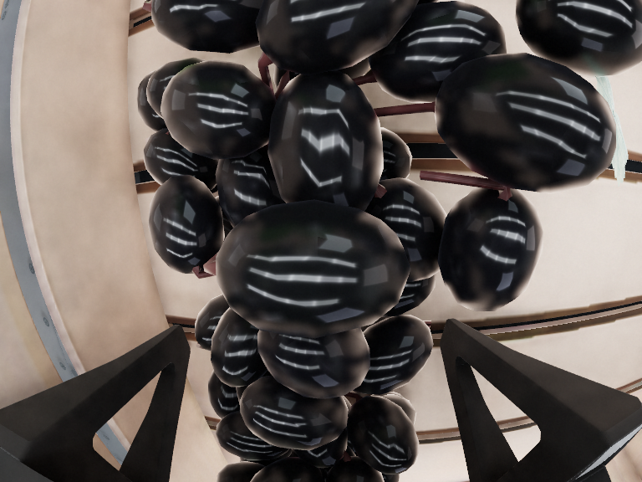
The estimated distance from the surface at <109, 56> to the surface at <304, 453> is 6.2 inches.
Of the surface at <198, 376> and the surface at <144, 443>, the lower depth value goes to the surface at <144, 443>.
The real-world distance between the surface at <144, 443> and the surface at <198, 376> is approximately 2.7 inches.
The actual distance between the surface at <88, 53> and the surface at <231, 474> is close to 6.3 inches.
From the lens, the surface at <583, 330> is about 4.1 inches away.
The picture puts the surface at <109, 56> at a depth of 3.3 inches.
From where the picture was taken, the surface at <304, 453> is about 2.7 inches away.
